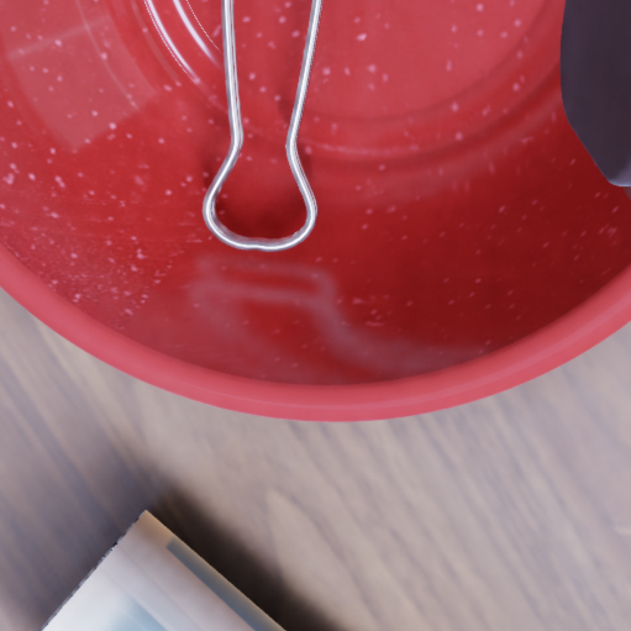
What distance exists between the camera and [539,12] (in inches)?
10.35

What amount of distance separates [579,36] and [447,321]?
10.9cm

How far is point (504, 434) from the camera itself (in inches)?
11.52

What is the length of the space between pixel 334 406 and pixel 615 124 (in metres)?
0.121

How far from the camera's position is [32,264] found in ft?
0.822

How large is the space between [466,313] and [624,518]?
2.89 inches

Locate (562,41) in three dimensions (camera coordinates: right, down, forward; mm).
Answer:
(25, -27, 145)

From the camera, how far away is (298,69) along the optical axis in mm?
279

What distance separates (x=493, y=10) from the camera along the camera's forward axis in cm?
26.5

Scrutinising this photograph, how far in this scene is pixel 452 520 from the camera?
30.2 cm

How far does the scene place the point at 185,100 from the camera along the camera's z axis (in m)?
0.282

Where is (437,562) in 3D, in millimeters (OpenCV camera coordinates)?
(26, 53, 306)

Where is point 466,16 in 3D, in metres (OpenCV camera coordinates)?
(0.028, -0.056, 0.267)

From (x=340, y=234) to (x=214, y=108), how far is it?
0.038 m

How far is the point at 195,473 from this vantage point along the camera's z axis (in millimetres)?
316

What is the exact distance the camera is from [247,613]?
292 millimetres
